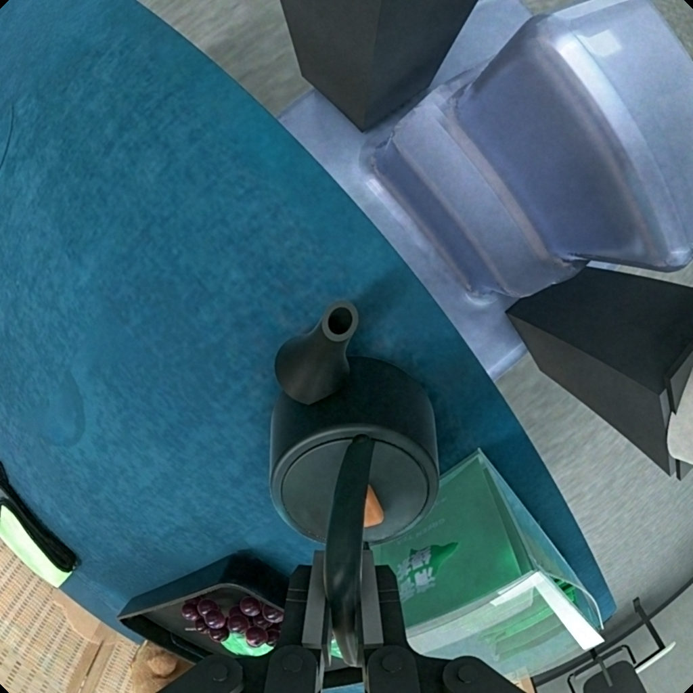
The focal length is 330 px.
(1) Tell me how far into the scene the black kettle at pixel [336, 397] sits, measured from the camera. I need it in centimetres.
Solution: 14.2 centimetres
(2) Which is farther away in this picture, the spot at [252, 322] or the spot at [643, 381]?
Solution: The spot at [643, 381]
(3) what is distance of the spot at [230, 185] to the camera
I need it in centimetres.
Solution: 14.8 centimetres
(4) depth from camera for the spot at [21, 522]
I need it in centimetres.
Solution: 21.6 centimetres
